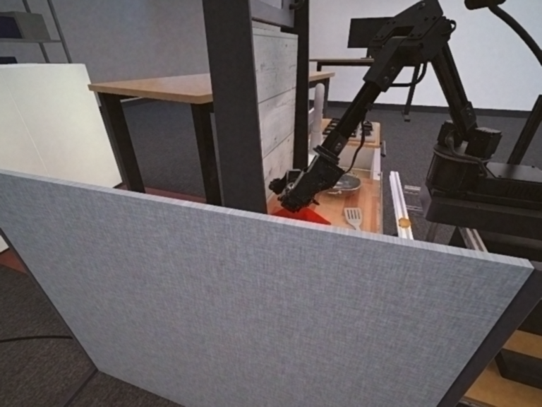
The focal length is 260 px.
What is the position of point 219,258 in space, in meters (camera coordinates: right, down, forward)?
(-0.069, 0.073, 0.349)

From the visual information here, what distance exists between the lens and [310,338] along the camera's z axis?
14.84 inches

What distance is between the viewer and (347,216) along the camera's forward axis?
537 mm

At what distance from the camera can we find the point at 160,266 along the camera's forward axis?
1.322 feet

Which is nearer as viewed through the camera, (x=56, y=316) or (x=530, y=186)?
(x=530, y=186)

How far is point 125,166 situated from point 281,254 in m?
1.185

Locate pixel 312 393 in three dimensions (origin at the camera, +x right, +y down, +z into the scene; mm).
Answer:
(73, 329, 454)

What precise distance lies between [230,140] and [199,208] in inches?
6.15

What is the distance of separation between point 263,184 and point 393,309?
10.19 inches

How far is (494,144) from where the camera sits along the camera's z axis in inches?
18.30

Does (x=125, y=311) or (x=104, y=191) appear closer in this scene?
(x=104, y=191)

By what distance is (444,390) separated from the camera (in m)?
0.343

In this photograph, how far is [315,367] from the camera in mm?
411

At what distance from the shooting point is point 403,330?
0.311 m

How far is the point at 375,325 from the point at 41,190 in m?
0.512

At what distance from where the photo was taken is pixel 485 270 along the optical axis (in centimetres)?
24.1

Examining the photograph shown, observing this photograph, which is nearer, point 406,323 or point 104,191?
point 406,323
